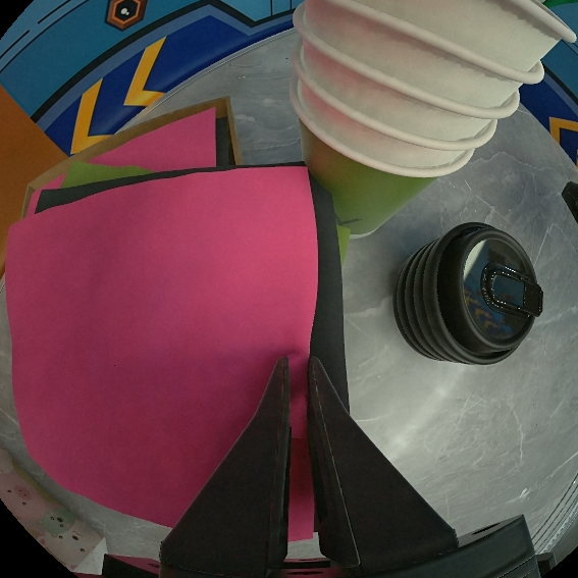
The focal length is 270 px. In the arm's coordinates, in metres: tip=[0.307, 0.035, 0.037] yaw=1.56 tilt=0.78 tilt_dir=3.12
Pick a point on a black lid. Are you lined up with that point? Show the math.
Black lid: at (423, 339)
Where the gripper would land if lowered vertically: (298, 367)
Gap right in the image ~ 0.079 m
Gap up in the image ~ 0.008 m
Image right, in the arm's axes = (cos(yaw), sin(yaw)) = (cos(1.56), sin(1.56)) = (0.011, 1.000)
Image up, in the arm's axes = (-sin(yaw), cos(yaw)) = (-1.000, 0.011)
Move = gap right * image right + gap up * image up = 0.079 * (0.011, 1.000) + 0.008 * (-1.000, 0.011) = (-0.007, 0.079) m
Goal = tip + move = (0.307, 0.035) + (-0.007, 0.079) = (0.300, 0.114) m
Distance to move = sqrt((-0.007)**2 + 0.079**2) = 0.079 m
Lined up (within 0.02 m)? 0.079 >= 0.02, so no
